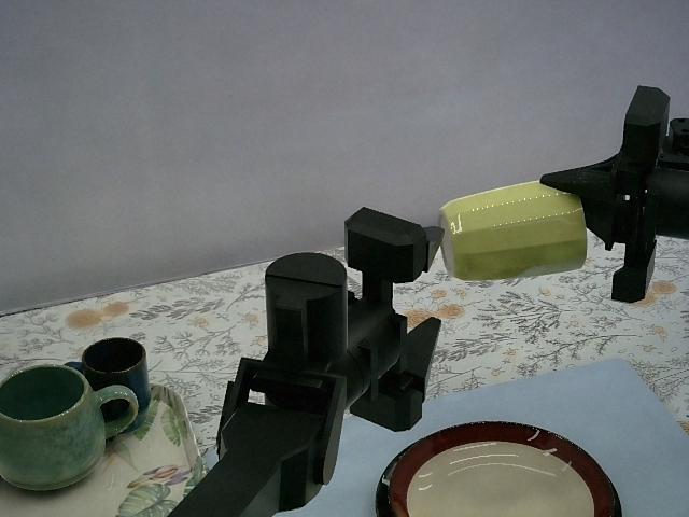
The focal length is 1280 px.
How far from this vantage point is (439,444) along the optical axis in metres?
1.24

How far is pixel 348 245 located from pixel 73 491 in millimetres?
445

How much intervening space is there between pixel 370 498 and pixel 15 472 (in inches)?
13.30

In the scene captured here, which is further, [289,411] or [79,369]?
[79,369]

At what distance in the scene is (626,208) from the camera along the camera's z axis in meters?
1.11

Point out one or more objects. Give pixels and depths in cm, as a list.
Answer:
- teal green mug (61,407): 129.9 cm
- light green mug (492,236): 108.6 cm

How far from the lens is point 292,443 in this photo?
83.9cm

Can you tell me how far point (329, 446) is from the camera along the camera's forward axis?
2.834 feet

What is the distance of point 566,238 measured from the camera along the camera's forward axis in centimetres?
109.1

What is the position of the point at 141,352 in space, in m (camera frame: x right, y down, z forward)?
(-0.206, 0.096, 1.302)

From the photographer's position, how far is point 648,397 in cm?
135.1

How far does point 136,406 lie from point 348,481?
0.724 feet

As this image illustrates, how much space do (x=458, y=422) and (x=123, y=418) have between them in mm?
341

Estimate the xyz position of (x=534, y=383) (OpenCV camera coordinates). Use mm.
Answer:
(204, 135, 1376)

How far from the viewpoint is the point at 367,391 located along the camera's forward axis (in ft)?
3.15

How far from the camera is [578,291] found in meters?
1.53

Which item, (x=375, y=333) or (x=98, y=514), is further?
(x=98, y=514)

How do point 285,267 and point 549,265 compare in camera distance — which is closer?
point 285,267
